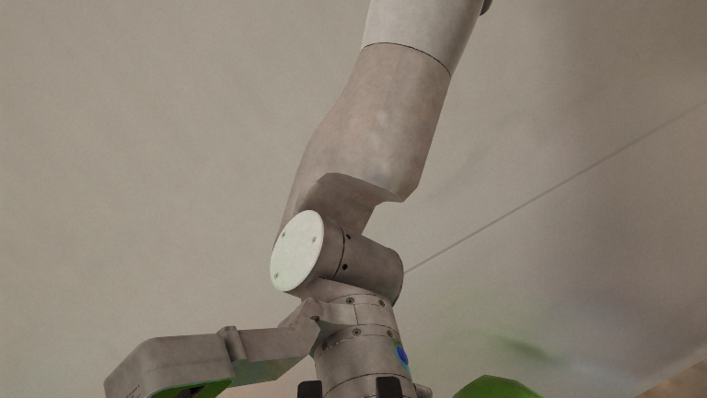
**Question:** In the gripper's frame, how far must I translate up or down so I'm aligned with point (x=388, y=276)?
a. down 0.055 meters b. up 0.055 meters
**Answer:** a. down 0.055 meters

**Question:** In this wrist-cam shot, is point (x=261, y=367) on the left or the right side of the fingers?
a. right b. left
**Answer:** b. left

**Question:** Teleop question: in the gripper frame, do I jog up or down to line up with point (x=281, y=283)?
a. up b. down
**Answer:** b. down

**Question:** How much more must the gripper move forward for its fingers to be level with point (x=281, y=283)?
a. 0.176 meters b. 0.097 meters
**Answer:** a. 0.176 meters

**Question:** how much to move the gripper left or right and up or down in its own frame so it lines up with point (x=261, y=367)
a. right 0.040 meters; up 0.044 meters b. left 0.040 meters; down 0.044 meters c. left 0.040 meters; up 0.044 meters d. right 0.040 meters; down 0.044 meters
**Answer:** b. left 0.040 meters; down 0.044 meters

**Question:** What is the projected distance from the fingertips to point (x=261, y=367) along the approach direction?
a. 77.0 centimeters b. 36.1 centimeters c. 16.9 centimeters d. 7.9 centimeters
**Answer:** d. 7.9 centimeters

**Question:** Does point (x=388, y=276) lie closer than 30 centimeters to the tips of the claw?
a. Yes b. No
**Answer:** a. Yes

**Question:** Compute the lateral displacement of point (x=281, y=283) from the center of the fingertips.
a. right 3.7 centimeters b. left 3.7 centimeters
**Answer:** b. left 3.7 centimeters

